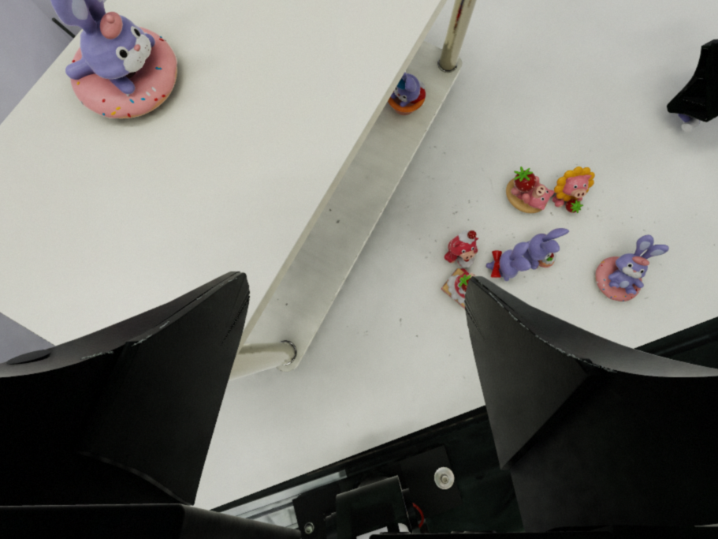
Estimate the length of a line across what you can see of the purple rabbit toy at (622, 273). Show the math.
Real span ≈ 10.4 cm
Edges: (606, 296), (649, 235)
Span in the image = √((649 - 606)² + (296 - 235)²) = 75 px
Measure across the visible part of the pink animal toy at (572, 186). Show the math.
Real span ≈ 4.4 cm
Edges: (558, 179), (586, 193)
Span in the image = √((586 - 558)² + (193 - 179)²) = 31 px
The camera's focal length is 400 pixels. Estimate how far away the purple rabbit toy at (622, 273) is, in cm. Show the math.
Depth = focal length · real span / span in the image = 400 · 10.4 / 75 = 55.5 cm
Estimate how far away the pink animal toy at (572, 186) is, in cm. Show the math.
Depth = focal length · real span / span in the image = 400 · 4.4 / 31 = 56.8 cm
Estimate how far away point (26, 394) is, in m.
0.06
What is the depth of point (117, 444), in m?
0.08
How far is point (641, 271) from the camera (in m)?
0.54
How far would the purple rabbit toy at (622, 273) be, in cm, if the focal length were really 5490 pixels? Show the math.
Depth = focal length · real span / span in the image = 5490 · 10.4 / 75 = 761.3 cm
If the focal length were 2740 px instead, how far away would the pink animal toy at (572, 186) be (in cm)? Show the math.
Depth = focal length · real span / span in the image = 2740 · 4.4 / 31 = 388.9 cm
